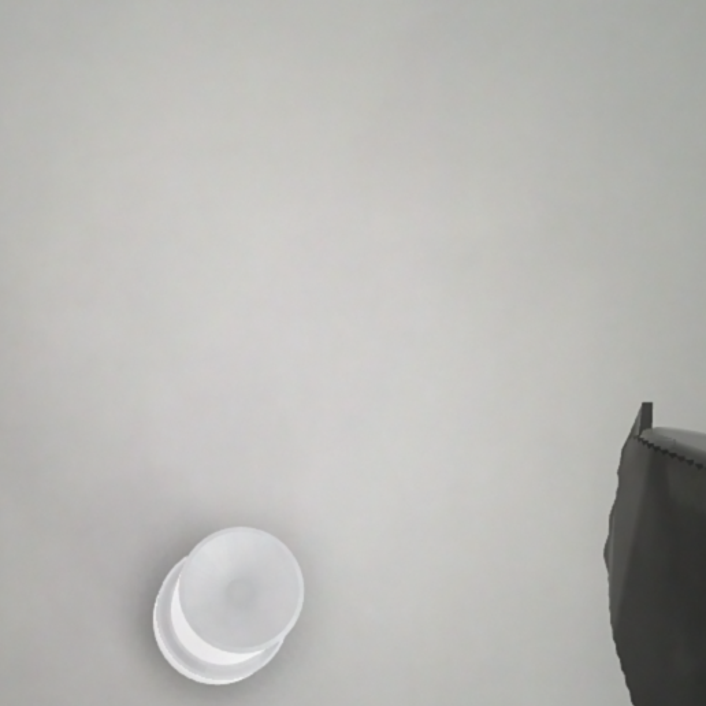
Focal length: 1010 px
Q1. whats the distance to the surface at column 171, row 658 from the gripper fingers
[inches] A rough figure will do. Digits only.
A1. 3

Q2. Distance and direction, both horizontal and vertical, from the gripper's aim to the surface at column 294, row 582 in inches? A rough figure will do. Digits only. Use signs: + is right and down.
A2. (0, 1)

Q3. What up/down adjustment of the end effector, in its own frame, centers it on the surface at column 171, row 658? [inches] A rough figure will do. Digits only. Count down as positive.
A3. 2

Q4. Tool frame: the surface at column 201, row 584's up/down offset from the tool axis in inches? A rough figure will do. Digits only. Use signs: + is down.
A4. 1

